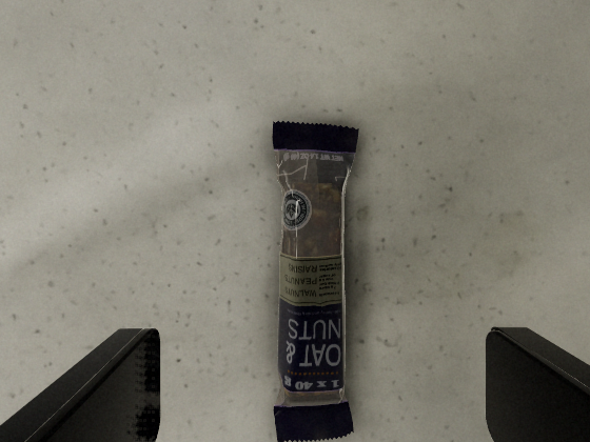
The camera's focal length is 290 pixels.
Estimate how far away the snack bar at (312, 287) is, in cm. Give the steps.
Physical size ≈ 16.2 cm
Edges: (310, 440), (315, 124)
Apparent size = √((315 − 310)² + (440 − 124)²) = 316 px
Depth = focal length × physical size ÷ apparent size = 290 × 16.2 ÷ 316 = 14.9 cm
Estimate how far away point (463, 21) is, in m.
0.171
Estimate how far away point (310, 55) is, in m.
0.160
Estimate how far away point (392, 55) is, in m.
0.166
